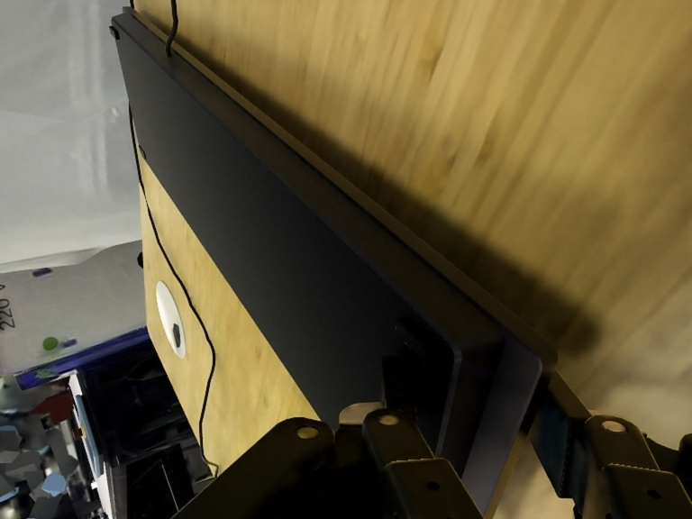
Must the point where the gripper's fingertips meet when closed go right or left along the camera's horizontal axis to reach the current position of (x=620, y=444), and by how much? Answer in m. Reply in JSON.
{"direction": "right", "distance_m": 0.021}

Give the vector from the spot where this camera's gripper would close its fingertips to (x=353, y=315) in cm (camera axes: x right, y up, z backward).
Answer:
(-3.4, 2.0, -2.3)

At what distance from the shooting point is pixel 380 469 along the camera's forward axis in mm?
104

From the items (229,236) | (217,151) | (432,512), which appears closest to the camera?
(432,512)

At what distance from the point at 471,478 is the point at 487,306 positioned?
63mm

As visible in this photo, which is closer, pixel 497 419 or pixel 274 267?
pixel 497 419

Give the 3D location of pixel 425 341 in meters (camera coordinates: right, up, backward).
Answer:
(0.022, -0.023, -0.150)

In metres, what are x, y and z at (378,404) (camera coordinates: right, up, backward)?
(0.009, -0.038, -0.139)

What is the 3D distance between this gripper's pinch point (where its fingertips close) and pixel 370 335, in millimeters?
35

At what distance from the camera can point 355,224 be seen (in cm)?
18.4

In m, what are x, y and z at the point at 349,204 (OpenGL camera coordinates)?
(0.001, 0.020, -0.194)

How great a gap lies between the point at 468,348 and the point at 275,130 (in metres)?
0.144

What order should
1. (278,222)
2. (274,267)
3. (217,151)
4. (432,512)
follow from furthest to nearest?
(217,151)
(274,267)
(278,222)
(432,512)

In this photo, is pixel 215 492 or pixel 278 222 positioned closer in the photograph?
pixel 215 492

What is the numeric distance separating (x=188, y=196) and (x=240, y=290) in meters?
0.088

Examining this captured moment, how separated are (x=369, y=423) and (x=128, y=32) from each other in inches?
14.33

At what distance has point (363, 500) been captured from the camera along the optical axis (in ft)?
0.387

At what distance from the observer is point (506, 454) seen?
0.155 m

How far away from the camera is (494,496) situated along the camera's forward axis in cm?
16.7

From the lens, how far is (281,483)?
3.95 inches

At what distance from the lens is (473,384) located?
0.150 meters

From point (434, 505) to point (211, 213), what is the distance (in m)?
0.266

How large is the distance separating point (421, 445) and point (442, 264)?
0.066 m

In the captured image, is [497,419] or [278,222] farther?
[278,222]

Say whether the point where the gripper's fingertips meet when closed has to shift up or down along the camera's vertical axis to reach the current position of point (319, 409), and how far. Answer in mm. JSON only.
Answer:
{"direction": "down", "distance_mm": 32}

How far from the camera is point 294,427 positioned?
0.118 meters

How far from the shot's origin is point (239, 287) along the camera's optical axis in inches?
12.63
